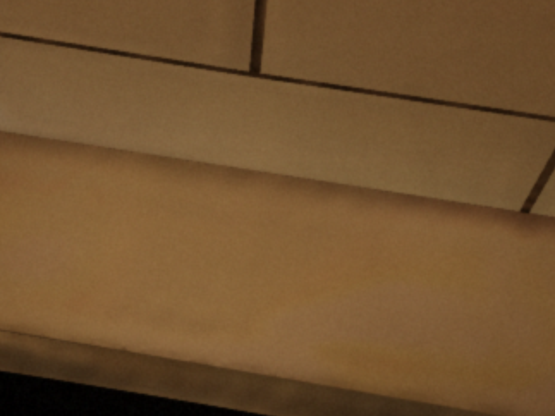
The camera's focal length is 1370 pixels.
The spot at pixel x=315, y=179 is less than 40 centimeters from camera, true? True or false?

true

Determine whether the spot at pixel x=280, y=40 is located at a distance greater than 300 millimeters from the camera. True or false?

false

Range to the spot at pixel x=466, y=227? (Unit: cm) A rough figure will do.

24 centimeters

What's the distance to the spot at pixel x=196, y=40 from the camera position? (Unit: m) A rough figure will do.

0.20 meters

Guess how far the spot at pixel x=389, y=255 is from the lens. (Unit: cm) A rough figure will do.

23 centimeters

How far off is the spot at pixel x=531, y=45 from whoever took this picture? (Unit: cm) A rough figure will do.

19 centimeters

